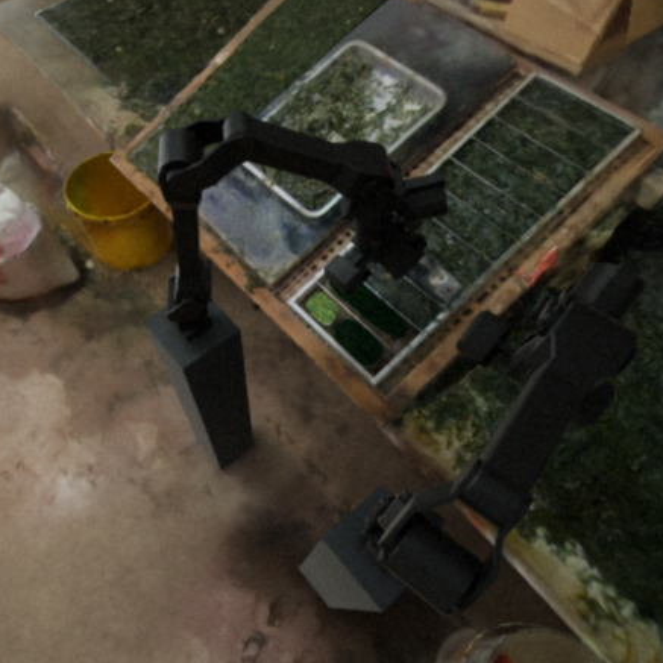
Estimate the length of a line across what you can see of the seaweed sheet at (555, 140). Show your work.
Actual span ≈ 21.9 cm
Edge pixels: (501, 109), (597, 164)
Apparent span = √((597 − 501)² + (164 − 109)²) = 111 px
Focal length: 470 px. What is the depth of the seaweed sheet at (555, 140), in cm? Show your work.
Depth = focal length × actual span / apparent span = 470 × 21.9 / 111 = 92.7 cm
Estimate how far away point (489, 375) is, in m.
0.912
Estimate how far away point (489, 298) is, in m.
0.884
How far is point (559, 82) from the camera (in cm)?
96.4
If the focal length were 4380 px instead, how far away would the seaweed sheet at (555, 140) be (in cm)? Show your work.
Depth = focal length × actual span / apparent span = 4380 × 21.9 / 111 = 864.2 cm
